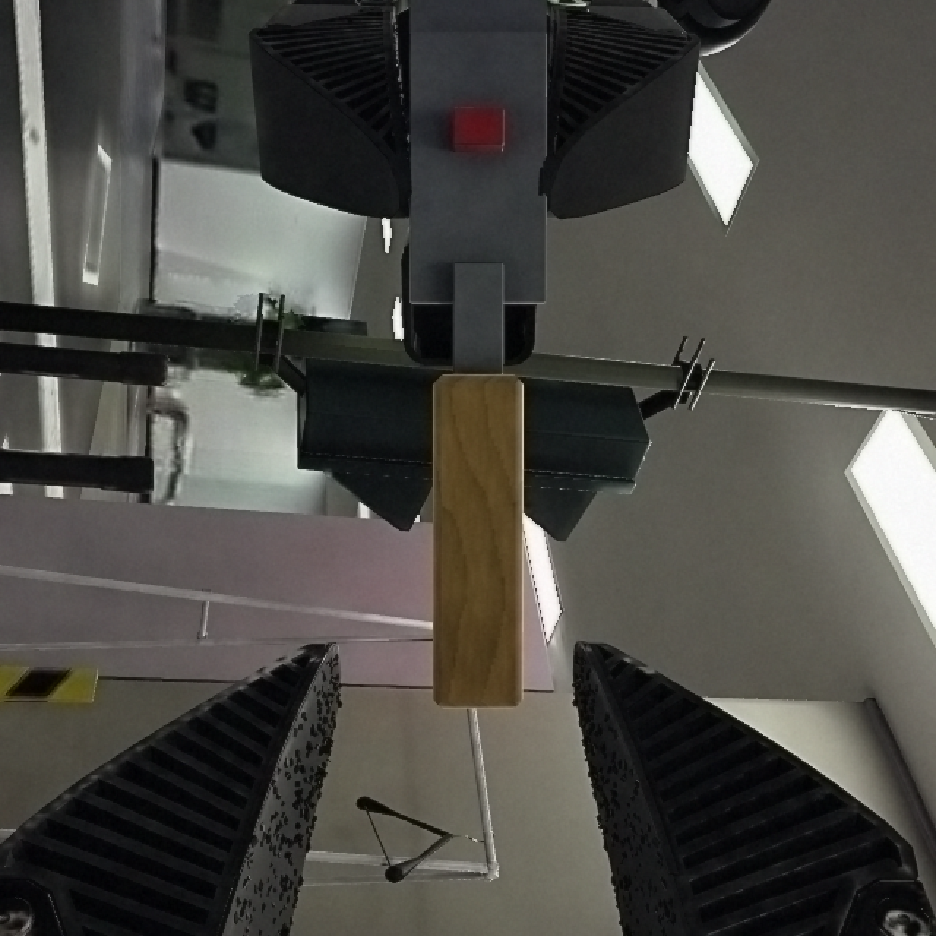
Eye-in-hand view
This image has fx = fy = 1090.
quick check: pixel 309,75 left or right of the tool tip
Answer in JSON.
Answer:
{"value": "left"}
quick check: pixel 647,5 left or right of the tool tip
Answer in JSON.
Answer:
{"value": "right"}
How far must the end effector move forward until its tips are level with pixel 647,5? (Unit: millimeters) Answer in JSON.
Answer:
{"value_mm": 132}
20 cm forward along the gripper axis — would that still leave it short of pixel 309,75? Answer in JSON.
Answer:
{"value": false}
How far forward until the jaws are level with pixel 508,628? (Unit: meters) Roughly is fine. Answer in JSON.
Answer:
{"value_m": 0.01}
